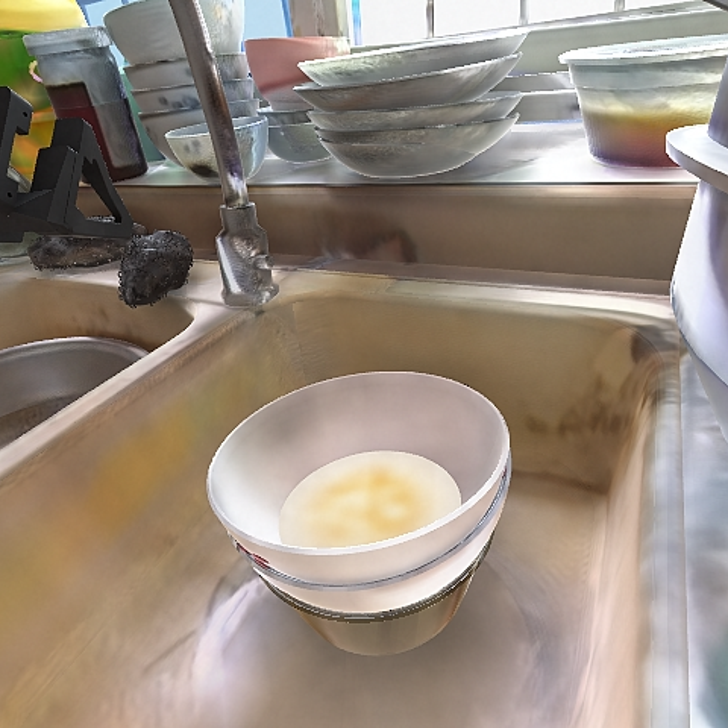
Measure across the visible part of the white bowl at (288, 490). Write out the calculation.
Actual size ~ 15.5 cm
Opposite edges: (219, 518), (509, 435)
Size in pixels = sqrt((509 - 219)**2 + (518 - 435)**2) = 302 px
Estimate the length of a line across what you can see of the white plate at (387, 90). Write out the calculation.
Actual size ~ 16.4 cm
Opposite edges: (309, 103), (506, 74)
Size in pixels = sqrt((506 - 309)**2 + (103 - 74)**2) = 199 px
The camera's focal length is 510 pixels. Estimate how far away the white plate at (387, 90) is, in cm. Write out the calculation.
Depth = focal length * actual size / size in pixels = 510 * 16.4 / 199 = 42.0 cm
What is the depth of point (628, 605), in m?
0.191
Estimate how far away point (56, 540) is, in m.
0.287
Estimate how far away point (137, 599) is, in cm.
33.1
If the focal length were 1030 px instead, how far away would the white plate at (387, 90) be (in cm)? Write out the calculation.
Depth = focal length * actual size / size in pixels = 1030 * 16.4 / 199 = 84.9 cm
